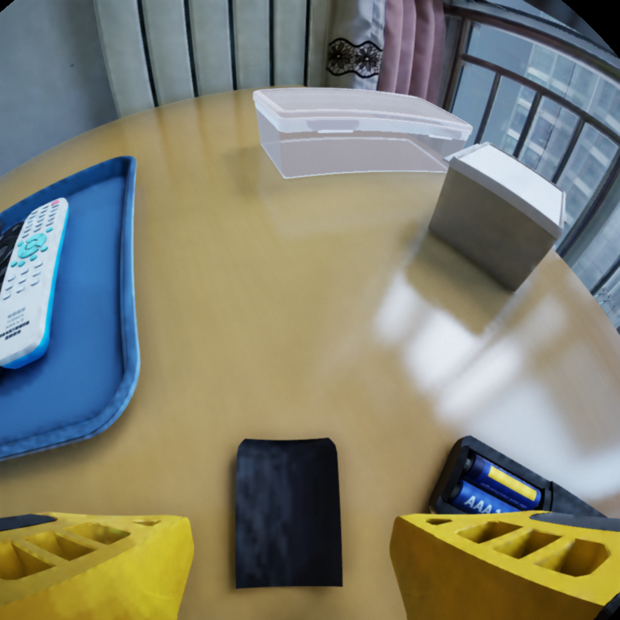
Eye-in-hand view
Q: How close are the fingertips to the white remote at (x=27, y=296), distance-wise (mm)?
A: Around 171 mm
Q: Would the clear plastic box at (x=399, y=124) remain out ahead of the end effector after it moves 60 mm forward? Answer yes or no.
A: Yes
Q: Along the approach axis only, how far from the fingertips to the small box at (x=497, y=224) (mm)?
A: Around 75 mm
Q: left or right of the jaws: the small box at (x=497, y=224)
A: Right
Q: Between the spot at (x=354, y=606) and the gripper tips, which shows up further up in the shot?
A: The gripper tips
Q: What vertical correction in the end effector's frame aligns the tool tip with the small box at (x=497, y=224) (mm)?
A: Up: 116 mm
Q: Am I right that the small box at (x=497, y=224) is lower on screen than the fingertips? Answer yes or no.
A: No
